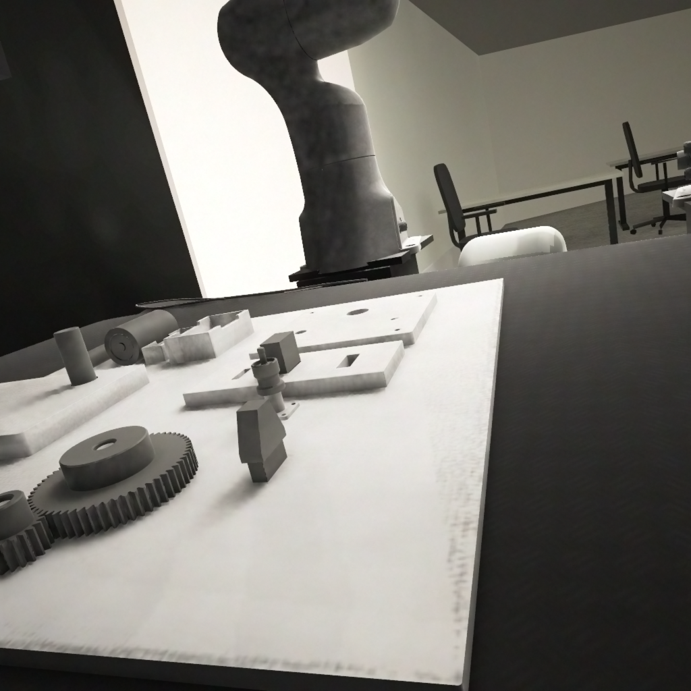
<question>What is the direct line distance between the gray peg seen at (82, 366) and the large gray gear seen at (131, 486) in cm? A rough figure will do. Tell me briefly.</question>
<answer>roughly 19 cm</answer>
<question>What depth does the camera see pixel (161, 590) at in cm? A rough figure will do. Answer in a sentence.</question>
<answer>I'd estimate 15 cm.</answer>
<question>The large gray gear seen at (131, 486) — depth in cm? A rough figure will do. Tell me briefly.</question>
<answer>Close to 20 cm.</answer>
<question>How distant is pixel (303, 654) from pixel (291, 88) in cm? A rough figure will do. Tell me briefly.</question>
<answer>Roughly 72 cm.</answer>
